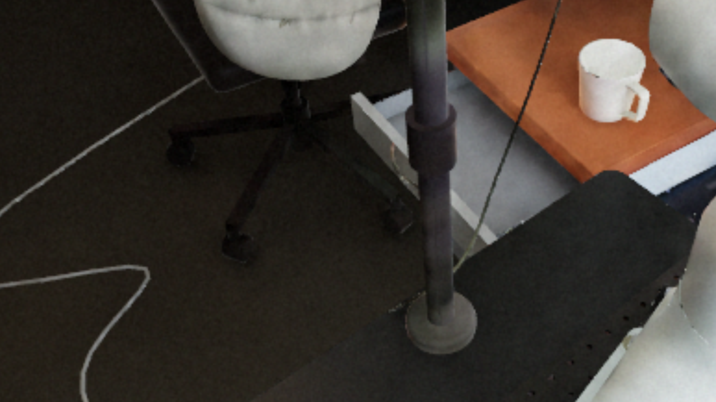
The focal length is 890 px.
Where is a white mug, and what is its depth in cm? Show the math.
Pixel: (615, 86)
Endpoints: (614, 39), (614, 121)
Size in pixels = 121 − 39 = 82 px
Actual size ≈ 12.0 cm
Depth = focal length × actual size / size in pixels = 890 × 12.0 / 82 = 130.2 cm
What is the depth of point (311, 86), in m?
2.256
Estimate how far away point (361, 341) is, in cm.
85.4
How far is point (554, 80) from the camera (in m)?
1.382
